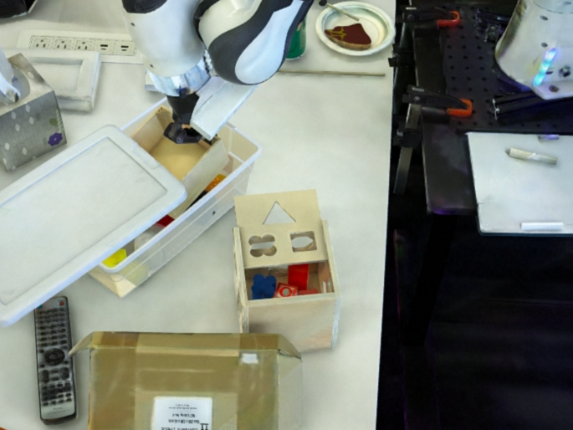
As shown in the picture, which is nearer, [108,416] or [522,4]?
[108,416]

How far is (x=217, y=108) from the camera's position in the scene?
4.387 ft

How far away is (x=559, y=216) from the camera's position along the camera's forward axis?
141.8 centimetres

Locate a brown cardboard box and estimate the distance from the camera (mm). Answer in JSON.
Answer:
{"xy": [183, 391], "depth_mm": 1307}

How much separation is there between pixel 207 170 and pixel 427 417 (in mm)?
895

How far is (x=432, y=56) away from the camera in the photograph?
5.367 ft

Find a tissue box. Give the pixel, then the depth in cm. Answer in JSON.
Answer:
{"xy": [38, 117], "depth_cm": 160.3}

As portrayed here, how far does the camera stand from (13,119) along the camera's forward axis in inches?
61.82

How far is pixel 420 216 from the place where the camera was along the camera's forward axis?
2564mm

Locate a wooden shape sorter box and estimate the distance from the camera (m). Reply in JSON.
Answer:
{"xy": [294, 323], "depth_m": 1.377}

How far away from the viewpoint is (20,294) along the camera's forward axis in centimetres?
136.0

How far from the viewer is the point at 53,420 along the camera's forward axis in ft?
4.42

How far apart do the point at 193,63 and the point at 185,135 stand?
0.16 meters

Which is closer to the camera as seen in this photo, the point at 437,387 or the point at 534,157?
the point at 534,157

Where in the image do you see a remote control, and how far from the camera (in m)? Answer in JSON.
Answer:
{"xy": [56, 412], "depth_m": 1.352}

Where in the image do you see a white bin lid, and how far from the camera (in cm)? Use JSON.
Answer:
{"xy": [115, 204], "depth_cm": 144.7}

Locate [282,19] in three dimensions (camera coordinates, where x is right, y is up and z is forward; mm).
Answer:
(-5, 240, 1196)

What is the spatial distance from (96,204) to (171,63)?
271mm

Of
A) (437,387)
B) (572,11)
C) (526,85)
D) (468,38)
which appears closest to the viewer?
(572,11)

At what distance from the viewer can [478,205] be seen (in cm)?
142.6

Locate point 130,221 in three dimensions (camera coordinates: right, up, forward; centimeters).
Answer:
(-22.6, -0.9, 142.2)

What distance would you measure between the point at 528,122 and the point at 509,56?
4.38 inches
